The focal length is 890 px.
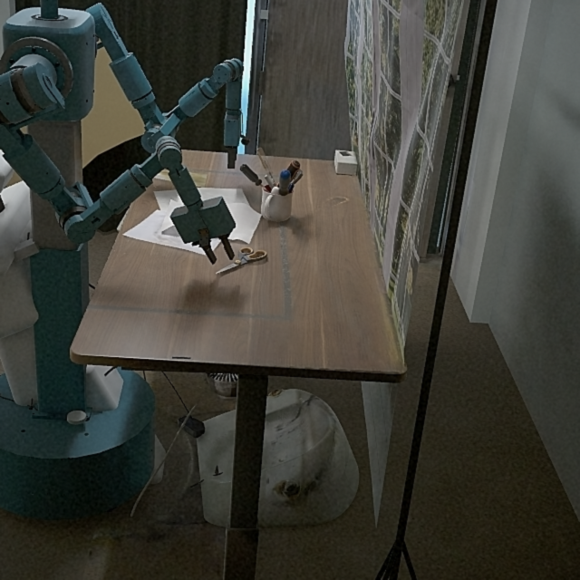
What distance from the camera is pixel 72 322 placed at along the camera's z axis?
258.8cm

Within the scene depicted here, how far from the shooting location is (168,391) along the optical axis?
3411 millimetres

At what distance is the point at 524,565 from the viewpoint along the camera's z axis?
8.884 feet

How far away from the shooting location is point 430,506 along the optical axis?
2.924 meters

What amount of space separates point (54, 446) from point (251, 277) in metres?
0.798

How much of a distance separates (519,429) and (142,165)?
188.5cm

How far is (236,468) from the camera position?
2.111 meters

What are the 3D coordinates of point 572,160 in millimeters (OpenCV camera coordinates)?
(1003, -459, 3181)

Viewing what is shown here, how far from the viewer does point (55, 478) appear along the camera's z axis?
2585 mm

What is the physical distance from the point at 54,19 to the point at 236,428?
3.681 feet

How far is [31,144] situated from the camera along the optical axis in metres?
2.066

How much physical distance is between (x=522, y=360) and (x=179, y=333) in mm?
1956

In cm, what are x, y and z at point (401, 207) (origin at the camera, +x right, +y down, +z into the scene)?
(27.2, -20.2, 217.6)

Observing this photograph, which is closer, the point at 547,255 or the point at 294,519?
the point at 294,519

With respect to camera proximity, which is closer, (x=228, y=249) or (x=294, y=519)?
(x=228, y=249)

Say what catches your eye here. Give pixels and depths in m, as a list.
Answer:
- white mug (276,207): 2.692 m
- small white box (343,160): 3.154 m

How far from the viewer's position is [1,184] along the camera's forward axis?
2.475 m

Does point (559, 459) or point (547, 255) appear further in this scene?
point (547, 255)
